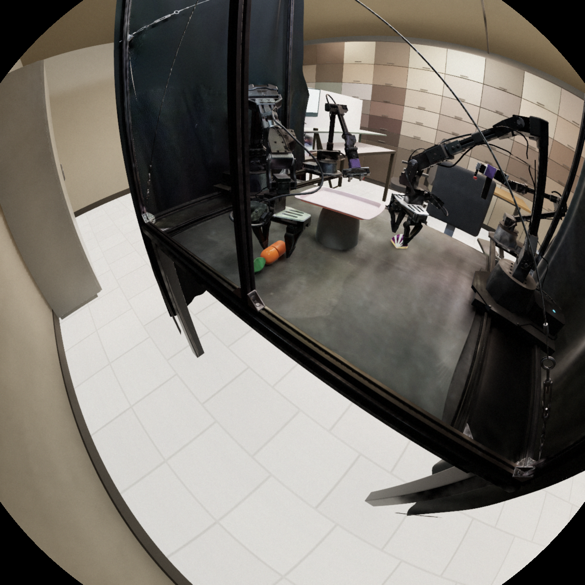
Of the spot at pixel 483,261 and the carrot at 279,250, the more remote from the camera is the spot at pixel 483,261.
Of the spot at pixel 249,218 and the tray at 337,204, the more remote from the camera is the tray at 337,204.
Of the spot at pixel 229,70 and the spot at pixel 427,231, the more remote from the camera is the spot at pixel 427,231.
